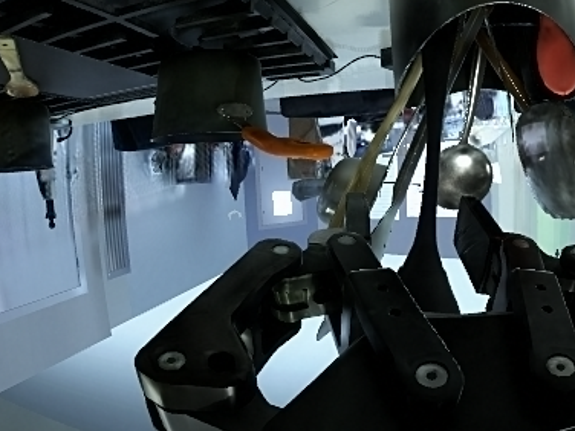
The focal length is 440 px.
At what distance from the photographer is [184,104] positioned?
0.532 metres

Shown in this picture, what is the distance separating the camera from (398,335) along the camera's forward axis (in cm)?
7.9

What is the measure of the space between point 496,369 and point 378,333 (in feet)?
0.083

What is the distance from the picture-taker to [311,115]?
4.220 ft

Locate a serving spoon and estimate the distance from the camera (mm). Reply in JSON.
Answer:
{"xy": [543, 167], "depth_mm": 282}

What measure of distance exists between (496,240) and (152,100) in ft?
3.395

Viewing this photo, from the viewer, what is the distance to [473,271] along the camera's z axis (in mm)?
139

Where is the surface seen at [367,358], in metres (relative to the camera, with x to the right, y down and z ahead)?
(0.016, 0.029, 0.084)

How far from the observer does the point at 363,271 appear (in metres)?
0.099

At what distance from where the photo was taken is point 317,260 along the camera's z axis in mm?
122

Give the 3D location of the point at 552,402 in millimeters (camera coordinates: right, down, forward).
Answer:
(47, 35, 64)

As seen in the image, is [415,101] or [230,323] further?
[415,101]

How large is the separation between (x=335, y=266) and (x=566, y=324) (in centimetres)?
5.8

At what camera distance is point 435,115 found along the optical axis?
178 millimetres

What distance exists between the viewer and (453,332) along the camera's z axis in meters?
0.088

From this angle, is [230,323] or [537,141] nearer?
[230,323]

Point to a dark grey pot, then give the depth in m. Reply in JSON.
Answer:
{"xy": [204, 92], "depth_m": 0.530}

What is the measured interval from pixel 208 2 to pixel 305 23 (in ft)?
0.421
